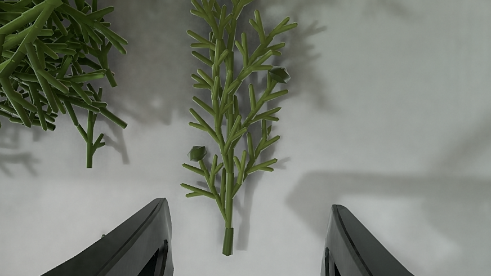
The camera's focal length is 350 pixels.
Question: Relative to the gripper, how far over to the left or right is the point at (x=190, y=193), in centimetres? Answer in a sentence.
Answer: Centering the tool tip on the point at (x=190, y=193) calls for a sideways translation of 2.3 centimetres to the left.

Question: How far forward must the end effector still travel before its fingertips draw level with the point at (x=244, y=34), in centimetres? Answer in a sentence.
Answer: In the gripper's forward direction, the gap from the tips to the point at (x=244, y=34) measures 4.8 centimetres.

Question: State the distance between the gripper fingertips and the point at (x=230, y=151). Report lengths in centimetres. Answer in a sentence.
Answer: The distance separating the point at (x=230, y=151) from the fingertips is 3.3 centimetres.

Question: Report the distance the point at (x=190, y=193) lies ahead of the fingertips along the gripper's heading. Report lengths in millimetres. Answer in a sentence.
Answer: The forward offset of the point at (x=190, y=193) from the gripper's fingertips along the tool axis is 27 millimetres.

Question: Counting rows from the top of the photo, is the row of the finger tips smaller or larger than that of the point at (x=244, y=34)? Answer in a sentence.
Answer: The row number is larger for the finger tips.

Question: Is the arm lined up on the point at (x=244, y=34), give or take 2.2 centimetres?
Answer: no

